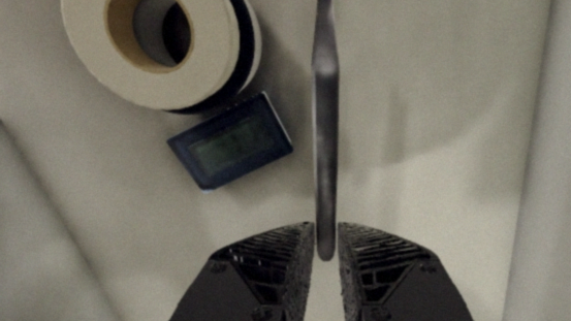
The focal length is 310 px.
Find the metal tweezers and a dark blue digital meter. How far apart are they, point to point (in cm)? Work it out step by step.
Metal tweezers: at (327, 46), depth ≈ 10.4 cm
Dark blue digital meter: at (223, 135), depth ≈ 14.2 cm
Offset across the image ≈ 5.3 cm
Depth offset = 14.2 - 10.4 = 3.8 cm
Distance = sqrt(offset across the image^2 + depth offset^2) = sqrt(5.3^2 + 3.8^2) = 6.5 cm
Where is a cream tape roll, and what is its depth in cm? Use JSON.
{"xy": [91, 0], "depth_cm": 8.8}
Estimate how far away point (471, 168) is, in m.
0.185
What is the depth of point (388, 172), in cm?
17.9
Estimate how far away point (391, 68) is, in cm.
15.5
